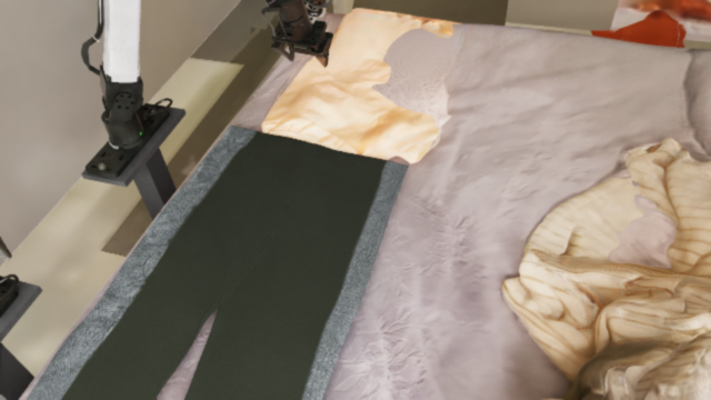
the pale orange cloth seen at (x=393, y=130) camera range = 1.117m
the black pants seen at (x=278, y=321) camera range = 0.822m
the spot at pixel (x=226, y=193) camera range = 1.008m
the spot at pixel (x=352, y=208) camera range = 0.983m
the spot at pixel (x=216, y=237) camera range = 0.935m
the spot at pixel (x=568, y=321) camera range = 0.790m
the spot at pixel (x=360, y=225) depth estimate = 0.955m
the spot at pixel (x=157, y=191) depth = 1.186m
